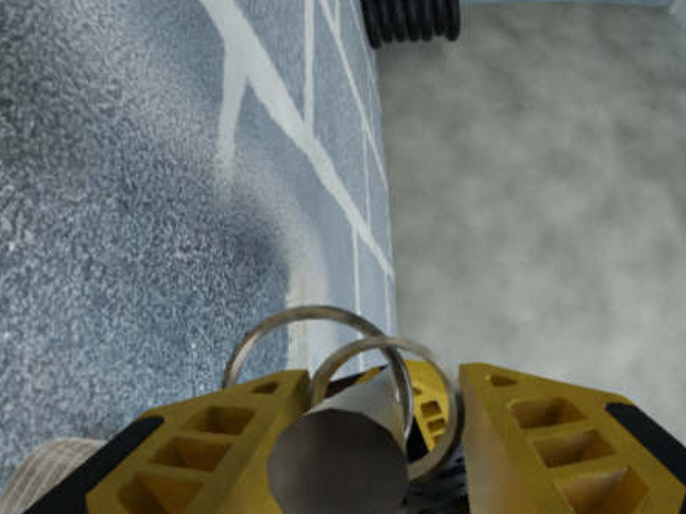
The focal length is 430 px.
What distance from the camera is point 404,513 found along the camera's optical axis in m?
0.08

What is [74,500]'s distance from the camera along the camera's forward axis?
0.04m

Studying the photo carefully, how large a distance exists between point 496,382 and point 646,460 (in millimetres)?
38

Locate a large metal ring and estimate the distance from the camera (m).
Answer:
(340,317), 0.104 m

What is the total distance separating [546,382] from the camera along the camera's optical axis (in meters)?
0.07

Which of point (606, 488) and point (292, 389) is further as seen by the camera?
point (292, 389)

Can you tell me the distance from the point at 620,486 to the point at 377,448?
4.0 centimetres

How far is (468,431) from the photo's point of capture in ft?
0.27

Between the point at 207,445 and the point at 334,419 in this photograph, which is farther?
the point at 207,445

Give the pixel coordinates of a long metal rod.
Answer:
(356,473)

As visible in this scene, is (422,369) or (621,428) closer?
(621,428)

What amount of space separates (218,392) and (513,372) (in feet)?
0.19

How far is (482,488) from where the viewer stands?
0.221 feet

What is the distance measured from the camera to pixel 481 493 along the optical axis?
68 mm

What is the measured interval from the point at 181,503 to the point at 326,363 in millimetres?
41

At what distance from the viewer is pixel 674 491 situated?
35 millimetres

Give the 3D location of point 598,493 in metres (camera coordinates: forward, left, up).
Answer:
(0.046, -0.035, -0.034)

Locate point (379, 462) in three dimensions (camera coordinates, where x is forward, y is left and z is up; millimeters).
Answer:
(32, -3, -16)

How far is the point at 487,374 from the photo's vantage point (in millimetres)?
80
